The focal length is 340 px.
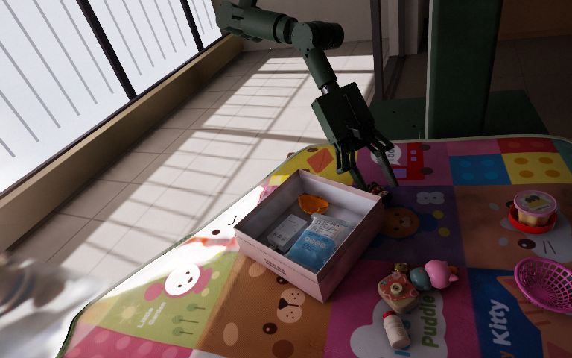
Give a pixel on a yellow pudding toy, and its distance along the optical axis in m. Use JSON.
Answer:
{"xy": [531, 209], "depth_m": 0.539}

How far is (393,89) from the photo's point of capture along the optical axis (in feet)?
6.994

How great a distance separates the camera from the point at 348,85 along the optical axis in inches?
26.52

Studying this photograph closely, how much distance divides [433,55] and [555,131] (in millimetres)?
1049

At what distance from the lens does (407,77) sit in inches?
87.65

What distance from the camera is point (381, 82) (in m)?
1.729

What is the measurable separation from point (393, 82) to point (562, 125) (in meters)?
0.954

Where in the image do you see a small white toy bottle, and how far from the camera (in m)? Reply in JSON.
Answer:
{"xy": [394, 335], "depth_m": 0.457}

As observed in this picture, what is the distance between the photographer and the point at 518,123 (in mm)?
1080

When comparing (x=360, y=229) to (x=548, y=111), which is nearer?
(x=360, y=229)

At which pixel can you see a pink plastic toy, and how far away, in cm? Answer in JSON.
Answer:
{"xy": [543, 294], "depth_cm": 47.5}

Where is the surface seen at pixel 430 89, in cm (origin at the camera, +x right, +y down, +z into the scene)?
(39.0, -23.9, 91.3)

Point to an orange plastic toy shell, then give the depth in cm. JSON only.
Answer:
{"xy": [311, 202], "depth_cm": 71.4}

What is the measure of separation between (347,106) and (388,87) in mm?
1647

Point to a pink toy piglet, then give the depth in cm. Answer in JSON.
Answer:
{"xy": [442, 273], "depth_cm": 49.8}

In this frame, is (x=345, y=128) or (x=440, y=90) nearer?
(x=345, y=128)

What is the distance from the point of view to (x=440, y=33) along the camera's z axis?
81.4cm

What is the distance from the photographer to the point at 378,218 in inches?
24.05

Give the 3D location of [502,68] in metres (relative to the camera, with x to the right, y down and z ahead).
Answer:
(1.307, -0.668, 2.049)

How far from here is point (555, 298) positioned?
470 mm

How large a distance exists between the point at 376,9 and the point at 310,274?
1.405m

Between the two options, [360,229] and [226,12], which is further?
[226,12]
